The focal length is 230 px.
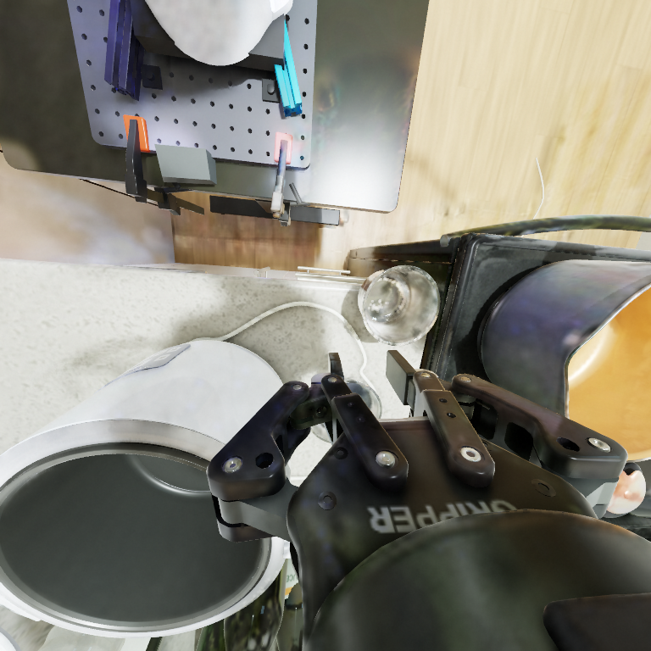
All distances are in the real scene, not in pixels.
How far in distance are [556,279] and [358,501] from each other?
37.4 cm

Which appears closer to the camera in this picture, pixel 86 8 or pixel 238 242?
pixel 86 8

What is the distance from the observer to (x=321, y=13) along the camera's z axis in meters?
0.315

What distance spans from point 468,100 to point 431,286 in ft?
4.542

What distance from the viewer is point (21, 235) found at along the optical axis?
476mm

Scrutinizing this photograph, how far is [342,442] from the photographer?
0.280 ft

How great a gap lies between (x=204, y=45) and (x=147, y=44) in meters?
0.080

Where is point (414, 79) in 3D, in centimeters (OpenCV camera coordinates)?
(13.1, -36.4, 34.4)

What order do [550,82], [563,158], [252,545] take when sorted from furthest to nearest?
[563,158], [550,82], [252,545]

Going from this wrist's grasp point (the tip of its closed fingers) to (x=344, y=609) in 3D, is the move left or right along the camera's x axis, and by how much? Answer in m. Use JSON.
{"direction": "left", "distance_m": 0.024}

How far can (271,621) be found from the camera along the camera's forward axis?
1.101 feet

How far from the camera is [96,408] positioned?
0.638 feet

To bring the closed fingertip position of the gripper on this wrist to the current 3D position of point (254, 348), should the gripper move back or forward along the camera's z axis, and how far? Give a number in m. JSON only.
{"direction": "forward", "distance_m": 0.216}

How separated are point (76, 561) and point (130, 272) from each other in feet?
1.116

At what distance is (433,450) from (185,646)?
64.9 centimetres

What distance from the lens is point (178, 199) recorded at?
17.54 inches

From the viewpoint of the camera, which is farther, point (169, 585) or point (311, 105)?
point (311, 105)

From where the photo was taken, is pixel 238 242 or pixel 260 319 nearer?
pixel 260 319

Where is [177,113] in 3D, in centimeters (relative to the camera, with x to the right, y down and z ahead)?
(-20.6, -29.5, 32.4)

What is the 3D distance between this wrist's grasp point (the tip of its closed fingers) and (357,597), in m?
0.138

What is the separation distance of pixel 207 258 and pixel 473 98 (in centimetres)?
148.6

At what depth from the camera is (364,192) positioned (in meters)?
0.384

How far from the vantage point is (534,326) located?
281 millimetres

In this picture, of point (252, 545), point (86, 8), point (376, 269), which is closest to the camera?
point (252, 545)

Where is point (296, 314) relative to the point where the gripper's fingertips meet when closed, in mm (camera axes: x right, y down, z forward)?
(-75, -45, 207)

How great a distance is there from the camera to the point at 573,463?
0.074 m

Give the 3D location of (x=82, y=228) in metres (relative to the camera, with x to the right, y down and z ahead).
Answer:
(-0.632, -0.253, 0.606)
